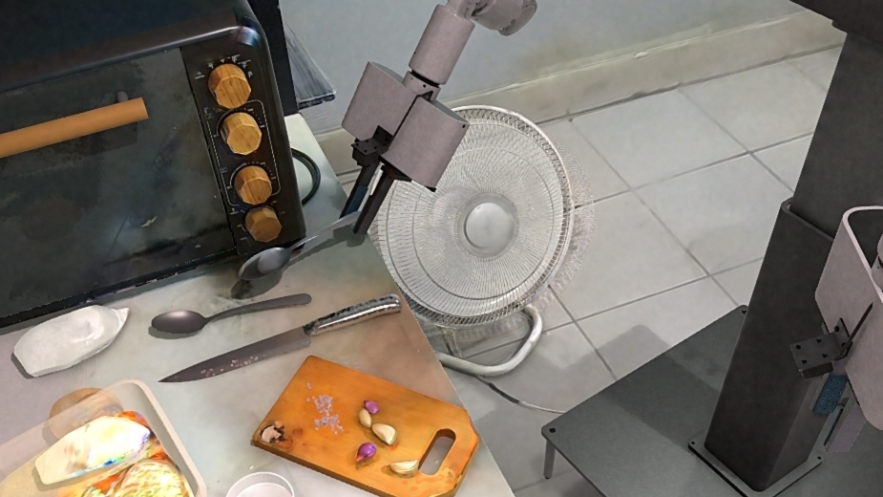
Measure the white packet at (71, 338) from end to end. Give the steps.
True span ~ 13.9 cm
Edge pixels: (18, 360), (126, 316)
Span in the image = sqrt((126 - 18)**2 + (360 - 316)**2) = 117 px
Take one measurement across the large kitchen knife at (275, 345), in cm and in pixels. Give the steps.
True span ~ 28.7 cm
Edge pixels: (177, 382), (399, 299)
Span in the image = sqrt((399 - 177)**2 + (382 - 299)**2) = 237 px
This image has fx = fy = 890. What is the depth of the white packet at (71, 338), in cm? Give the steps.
Depth = focal length * true span / span in the image = 890 * 13.9 / 117 = 105.7 cm
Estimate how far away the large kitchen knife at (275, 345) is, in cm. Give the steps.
Depth = focal length * true span / span in the image = 890 * 28.7 / 237 = 107.8 cm
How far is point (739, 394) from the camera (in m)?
1.514
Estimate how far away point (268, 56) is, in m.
0.990
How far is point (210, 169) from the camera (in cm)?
105.8
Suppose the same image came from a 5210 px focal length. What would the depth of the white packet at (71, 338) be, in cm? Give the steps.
Depth = focal length * true span / span in the image = 5210 * 13.9 / 117 = 619.0 cm
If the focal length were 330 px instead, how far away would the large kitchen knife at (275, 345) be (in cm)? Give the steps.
Depth = focal length * true span / span in the image = 330 * 28.7 / 237 = 40.0 cm
